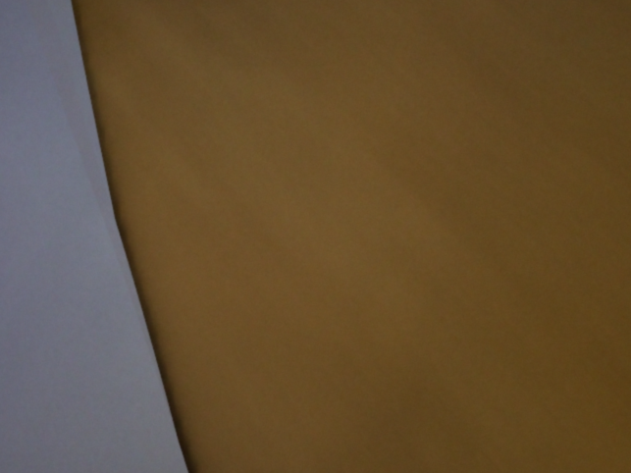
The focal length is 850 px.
[request] does pixel (x=236, y=332) sit further than 0.2 m away from the lens
Write 1 for yes and 0 for no.
[reply] 0
[request] does pixel (x=245, y=387) sit further than 0.08 m away from the lens
Write 1 for yes and 0 for no.
[reply] 1
[request] does pixel (x=122, y=143) sit further than 0.3 m away from the lens
Write 1 for yes and 0 for no.
[reply] 0
[request] does pixel (x=11, y=73) sit further than 0.1 m away from the lens
Write 1 for yes and 0 for no.
[reply] 1
[request] does pixel (x=467, y=44) sit further than 0.11 m away from the lens
Write 1 for yes and 0 for no.
[reply] 1
[request] does pixel (x=146, y=394) sit further than 0.08 m away from the lens
Write 1 for yes and 0 for no.
[reply] 1
[request] What's the camera's distance to pixel (x=566, y=268)? In meters, please.
[reply] 0.152 m
